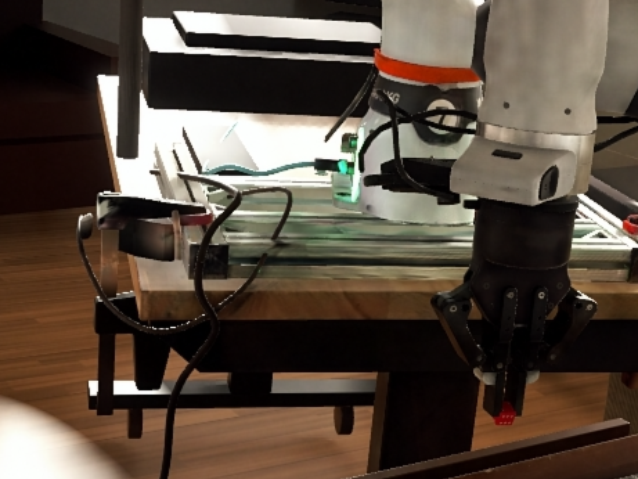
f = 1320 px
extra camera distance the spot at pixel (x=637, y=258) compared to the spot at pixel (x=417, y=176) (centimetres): 38
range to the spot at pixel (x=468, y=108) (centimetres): 135
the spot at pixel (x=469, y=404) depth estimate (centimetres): 139
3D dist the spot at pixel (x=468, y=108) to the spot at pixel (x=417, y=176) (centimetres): 35
